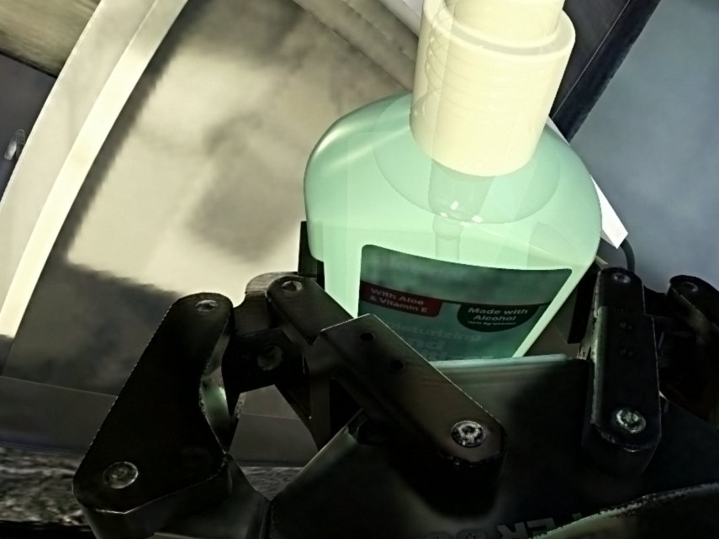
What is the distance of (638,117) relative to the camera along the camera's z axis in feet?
4.664

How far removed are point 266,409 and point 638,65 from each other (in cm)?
153.7

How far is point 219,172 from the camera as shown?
35.8 centimetres

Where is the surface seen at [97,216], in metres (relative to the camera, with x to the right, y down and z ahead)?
(-0.169, -0.035, 0.323)

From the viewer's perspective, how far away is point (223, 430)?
0.103m

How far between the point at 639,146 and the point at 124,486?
1626 mm

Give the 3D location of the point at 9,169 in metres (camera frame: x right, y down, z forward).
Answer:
(-0.306, -0.090, 0.403)

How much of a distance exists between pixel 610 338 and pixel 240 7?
292mm

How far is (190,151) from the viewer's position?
33.6 cm

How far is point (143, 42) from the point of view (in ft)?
0.633

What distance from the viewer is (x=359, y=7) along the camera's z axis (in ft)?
0.778

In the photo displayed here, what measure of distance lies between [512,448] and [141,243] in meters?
0.328

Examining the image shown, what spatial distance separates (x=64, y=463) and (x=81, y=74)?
18.2 cm

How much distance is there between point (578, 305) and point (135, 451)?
0.111 m

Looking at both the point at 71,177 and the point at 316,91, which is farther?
the point at 316,91

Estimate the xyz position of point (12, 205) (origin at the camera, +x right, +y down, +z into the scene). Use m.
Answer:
(-0.192, -0.037, 0.257)

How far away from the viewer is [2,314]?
220 mm

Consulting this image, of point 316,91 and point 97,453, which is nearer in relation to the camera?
point 97,453

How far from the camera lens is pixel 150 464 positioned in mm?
71

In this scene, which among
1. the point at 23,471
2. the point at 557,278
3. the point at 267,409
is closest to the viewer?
the point at 557,278

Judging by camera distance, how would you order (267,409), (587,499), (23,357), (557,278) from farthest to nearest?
(267,409) > (23,357) > (557,278) > (587,499)

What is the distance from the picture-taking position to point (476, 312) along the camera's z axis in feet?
0.429

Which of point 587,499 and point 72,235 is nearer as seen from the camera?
point 587,499
